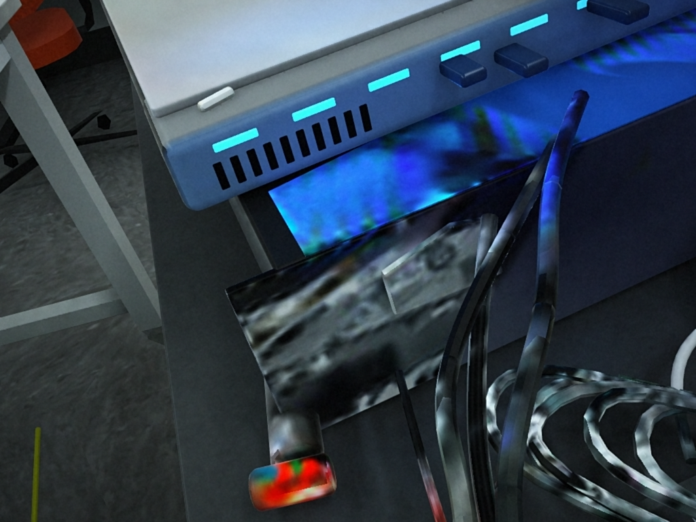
The depth of the spot at x=384, y=11 is 288 millimeters.
Looking at the spot at x=141, y=295 and the spot at x=41, y=153, the camera sits closer to the spot at x=41, y=153.
The spot at x=232, y=425 appears at a camera distance of 296 millimeters.
Along the camera's viewing axis, the spot at x=462, y=391 is 283 millimeters out.
